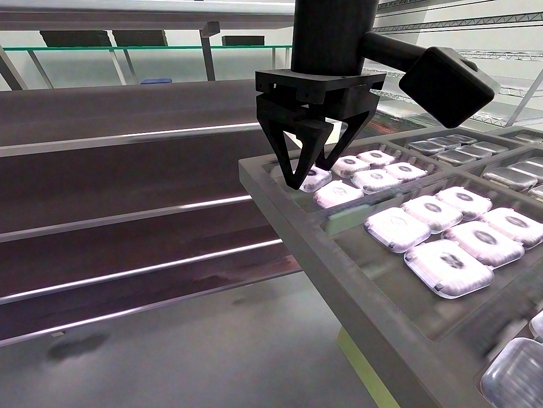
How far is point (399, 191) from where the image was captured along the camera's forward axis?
19.2 cm

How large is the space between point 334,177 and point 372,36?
0.452ft

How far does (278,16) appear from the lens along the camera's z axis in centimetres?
36.2

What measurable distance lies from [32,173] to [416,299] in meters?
0.852

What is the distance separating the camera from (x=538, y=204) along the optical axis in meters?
0.181

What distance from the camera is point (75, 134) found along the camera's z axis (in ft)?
1.150

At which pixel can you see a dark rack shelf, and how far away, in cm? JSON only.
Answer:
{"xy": [127, 119], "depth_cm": 41.5}

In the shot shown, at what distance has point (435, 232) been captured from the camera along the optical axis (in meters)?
0.170

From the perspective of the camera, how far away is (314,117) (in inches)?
8.92

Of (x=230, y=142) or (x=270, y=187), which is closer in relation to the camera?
(x=270, y=187)

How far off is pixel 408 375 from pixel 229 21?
597mm

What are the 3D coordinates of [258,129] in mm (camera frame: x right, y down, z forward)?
(-25, -139, 390)

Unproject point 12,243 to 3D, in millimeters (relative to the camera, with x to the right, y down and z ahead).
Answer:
(-732, 112, 587)

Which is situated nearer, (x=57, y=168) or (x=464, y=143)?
(x=464, y=143)

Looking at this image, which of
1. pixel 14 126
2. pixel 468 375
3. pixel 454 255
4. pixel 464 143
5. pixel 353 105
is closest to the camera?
pixel 468 375

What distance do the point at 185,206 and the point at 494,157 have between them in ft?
1.647

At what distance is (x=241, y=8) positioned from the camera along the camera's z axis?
28.8 cm

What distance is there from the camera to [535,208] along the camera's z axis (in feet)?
0.581
